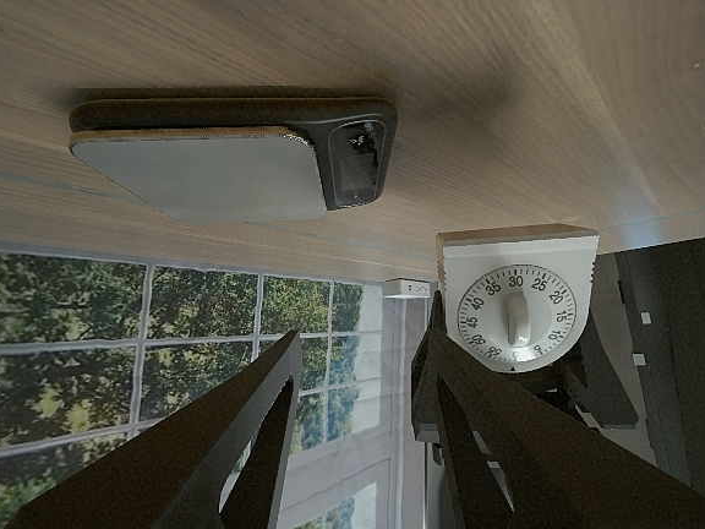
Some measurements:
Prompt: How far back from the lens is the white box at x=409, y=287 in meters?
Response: 0.910 m

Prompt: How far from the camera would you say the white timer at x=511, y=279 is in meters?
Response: 0.174 m

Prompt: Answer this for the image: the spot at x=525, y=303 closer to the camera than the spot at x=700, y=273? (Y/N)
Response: Y

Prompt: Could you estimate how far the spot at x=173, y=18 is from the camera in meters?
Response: 0.153 m

